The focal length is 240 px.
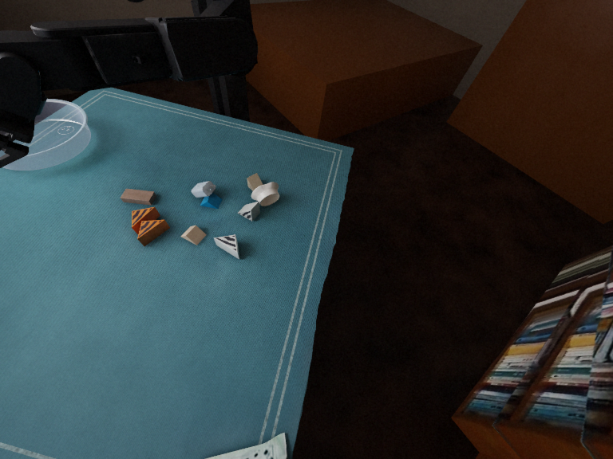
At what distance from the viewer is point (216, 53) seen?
428 mm

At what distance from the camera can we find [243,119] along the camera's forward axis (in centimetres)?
90.2

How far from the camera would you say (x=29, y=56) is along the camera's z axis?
318mm

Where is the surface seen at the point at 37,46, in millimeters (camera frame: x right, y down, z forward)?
(-359, -244, 316)

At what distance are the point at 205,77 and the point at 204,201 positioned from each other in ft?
0.776

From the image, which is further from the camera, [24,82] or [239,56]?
[239,56]

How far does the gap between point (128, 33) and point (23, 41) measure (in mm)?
123

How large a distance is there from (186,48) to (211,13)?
0.375 ft

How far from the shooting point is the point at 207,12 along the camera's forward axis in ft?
1.494

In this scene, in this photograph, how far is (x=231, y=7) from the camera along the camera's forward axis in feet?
1.394

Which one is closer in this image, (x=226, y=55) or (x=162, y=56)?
(x=162, y=56)

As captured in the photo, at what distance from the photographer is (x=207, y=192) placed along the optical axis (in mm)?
505

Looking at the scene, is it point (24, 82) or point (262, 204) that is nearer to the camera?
point (24, 82)

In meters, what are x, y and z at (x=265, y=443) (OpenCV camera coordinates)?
(-0.055, 0.288, 0.318)

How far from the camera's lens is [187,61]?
405mm

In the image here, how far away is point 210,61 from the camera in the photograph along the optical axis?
42.8 cm

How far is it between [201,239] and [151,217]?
0.363 feet
